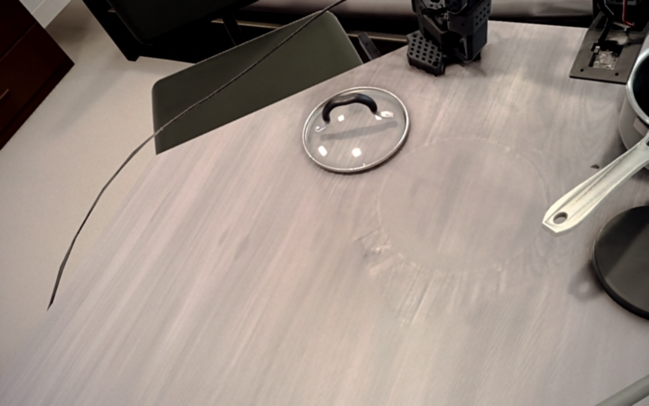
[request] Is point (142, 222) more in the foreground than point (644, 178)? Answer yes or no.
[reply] No
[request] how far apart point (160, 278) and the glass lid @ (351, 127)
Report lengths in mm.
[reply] ~311 millimetres
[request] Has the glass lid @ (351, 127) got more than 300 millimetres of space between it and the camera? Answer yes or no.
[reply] Yes
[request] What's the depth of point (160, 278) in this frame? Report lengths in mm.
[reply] 635 millimetres from the camera.
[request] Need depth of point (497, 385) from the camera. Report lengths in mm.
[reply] About 465 millimetres.
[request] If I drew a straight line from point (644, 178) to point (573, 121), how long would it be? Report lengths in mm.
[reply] Roughly 105 millimetres in a straight line.
